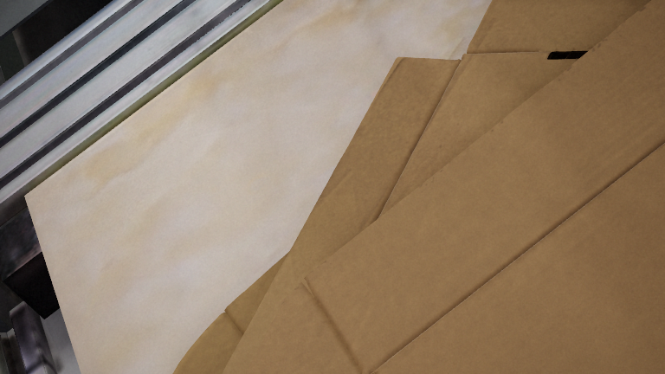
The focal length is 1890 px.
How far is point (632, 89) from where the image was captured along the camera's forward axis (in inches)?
25.89

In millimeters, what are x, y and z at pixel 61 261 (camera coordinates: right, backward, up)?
(-119, -830, -33)

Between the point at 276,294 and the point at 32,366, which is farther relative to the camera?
the point at 32,366

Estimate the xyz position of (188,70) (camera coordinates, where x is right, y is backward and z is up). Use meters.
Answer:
(-0.067, -0.877, 0.054)

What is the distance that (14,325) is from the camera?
89.8 cm

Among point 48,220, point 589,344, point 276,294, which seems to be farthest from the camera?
point 48,220

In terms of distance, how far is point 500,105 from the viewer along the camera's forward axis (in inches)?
27.51

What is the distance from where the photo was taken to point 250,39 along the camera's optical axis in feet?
2.821

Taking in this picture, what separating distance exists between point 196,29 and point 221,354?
0.218 meters

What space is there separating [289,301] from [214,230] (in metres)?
0.109

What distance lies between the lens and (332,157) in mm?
772

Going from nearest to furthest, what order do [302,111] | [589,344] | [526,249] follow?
[589,344], [526,249], [302,111]

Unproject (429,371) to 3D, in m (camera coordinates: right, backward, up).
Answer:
(0.032, -0.625, -0.061)

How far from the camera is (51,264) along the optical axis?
83.3cm

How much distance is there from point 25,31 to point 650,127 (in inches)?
20.93

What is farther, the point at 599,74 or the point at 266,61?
the point at 266,61

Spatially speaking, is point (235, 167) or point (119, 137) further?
point (119, 137)

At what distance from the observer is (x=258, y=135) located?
2.657 feet

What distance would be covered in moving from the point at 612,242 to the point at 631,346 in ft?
0.150

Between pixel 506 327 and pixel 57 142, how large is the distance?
34.7 cm

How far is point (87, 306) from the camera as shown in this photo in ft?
2.620

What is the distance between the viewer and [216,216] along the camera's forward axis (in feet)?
2.592

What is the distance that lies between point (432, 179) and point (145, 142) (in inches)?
8.21
